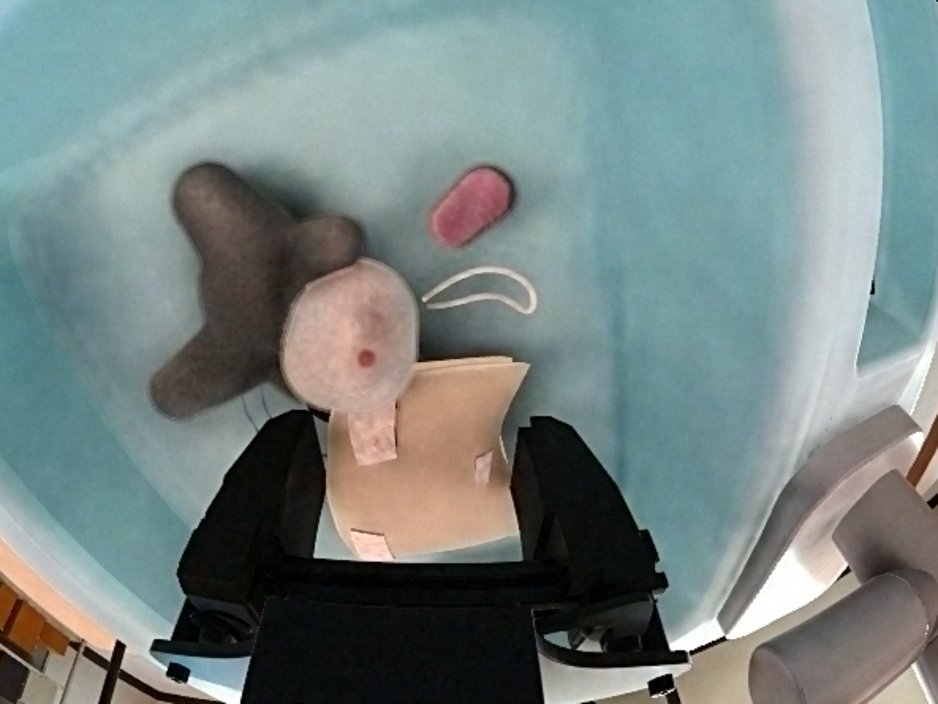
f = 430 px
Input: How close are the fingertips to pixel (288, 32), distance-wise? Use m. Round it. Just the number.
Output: 0.11
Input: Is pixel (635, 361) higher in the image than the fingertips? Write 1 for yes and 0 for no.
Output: 1
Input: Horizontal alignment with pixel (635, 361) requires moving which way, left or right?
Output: right
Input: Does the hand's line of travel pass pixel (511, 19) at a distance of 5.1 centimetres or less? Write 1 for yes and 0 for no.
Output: 0
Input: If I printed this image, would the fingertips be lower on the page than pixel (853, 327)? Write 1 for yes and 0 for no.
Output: 1
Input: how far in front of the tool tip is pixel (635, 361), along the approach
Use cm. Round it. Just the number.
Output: 1
